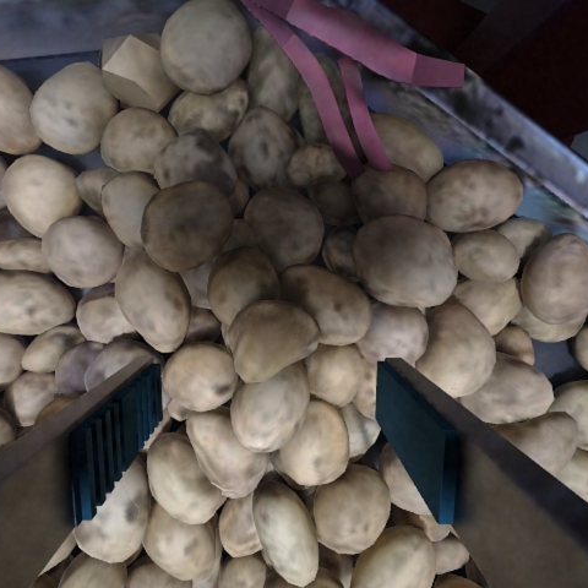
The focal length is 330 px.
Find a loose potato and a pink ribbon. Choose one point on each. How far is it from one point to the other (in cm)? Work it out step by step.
Loose potato: pixel (266, 350), depth ~ 14.9 cm
Pink ribbon: pixel (354, 31), depth ~ 15.1 cm
Offset in the image plane ~ 15.2 cm
Depth offset = 15.1 - 14.9 = 0.2 cm
Straight-line distance = sqrt(offset in the image plane**2 + depth offset**2) = sqrt(15.2**2 + 0.2**2) = 15.2 cm
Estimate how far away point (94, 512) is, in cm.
7.2
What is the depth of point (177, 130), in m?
0.213
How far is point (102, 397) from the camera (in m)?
0.082
